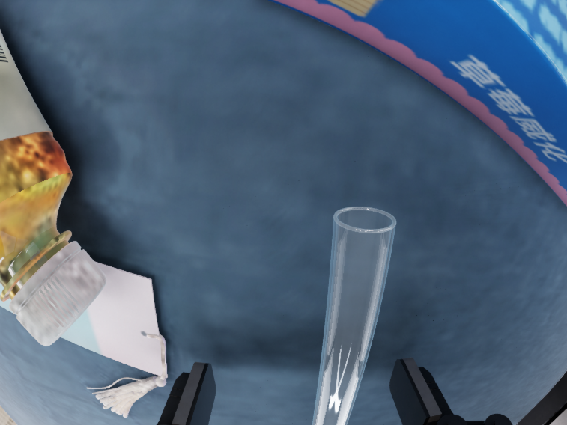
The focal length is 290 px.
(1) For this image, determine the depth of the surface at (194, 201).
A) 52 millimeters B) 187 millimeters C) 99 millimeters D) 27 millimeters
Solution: C
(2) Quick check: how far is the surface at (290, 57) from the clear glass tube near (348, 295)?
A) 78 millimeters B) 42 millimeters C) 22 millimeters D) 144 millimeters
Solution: A
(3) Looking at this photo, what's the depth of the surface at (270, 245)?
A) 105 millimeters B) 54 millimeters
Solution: A
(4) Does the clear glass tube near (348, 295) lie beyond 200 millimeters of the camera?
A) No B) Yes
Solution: A
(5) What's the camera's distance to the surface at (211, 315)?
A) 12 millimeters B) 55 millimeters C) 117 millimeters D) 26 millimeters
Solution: C
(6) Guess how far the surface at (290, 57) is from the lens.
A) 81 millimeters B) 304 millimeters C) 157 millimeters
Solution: A
